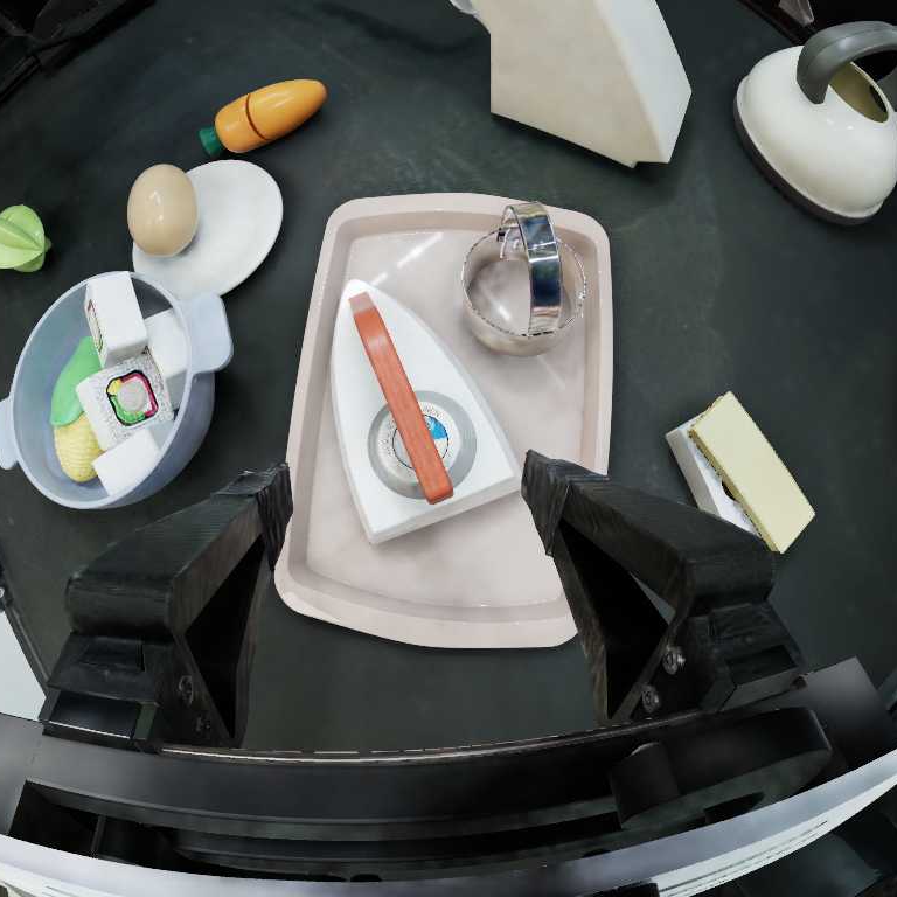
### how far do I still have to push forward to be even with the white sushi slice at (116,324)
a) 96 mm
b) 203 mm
a

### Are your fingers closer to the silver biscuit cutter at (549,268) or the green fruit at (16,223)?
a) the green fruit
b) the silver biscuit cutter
b

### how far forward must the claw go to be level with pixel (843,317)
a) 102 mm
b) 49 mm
a

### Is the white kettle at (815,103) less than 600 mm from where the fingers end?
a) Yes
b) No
a

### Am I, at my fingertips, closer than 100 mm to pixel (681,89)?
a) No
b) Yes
a

